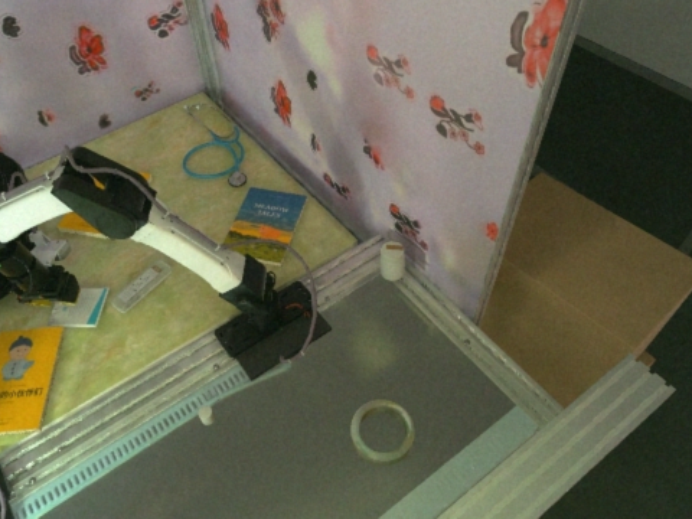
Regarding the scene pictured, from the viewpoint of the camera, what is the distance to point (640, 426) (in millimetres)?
1762

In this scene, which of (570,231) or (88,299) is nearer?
(88,299)

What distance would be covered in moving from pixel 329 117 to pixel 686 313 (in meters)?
1.568

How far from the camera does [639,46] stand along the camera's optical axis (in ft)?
5.450

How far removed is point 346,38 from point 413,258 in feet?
1.485

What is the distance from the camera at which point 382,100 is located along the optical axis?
976 millimetres

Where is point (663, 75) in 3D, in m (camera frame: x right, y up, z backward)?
(0.913, 0.530, -1.662)

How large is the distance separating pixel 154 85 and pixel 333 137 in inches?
24.33

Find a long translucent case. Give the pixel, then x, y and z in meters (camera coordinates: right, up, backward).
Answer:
[118, 302], at (-0.457, -0.085, -1.097)

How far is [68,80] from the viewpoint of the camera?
52.62 inches

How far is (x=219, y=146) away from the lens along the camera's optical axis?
4.658 ft

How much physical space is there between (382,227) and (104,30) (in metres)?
0.828

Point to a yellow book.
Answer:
[0, 382]

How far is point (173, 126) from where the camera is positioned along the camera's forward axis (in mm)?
1474

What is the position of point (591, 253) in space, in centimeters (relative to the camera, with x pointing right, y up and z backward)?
(51.3, 1.4, -120.0)

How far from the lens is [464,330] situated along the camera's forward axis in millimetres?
1073

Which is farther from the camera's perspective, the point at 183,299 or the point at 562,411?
the point at 183,299

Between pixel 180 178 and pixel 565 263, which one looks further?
pixel 180 178

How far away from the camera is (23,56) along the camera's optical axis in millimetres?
1241
